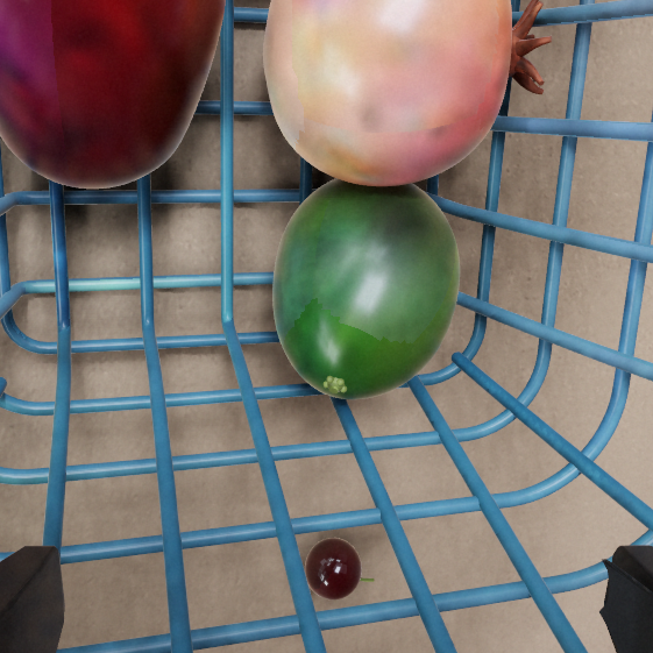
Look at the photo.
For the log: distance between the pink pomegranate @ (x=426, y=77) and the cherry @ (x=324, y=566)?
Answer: Close to 190 millimetres.
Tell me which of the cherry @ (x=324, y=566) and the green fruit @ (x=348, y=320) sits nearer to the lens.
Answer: The green fruit, by the look of it.
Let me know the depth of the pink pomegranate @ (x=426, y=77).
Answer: Its depth is about 180 millimetres.
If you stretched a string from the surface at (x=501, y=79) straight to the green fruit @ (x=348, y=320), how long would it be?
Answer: 76 millimetres
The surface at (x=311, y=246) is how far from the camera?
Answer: I'd estimate 211 millimetres.
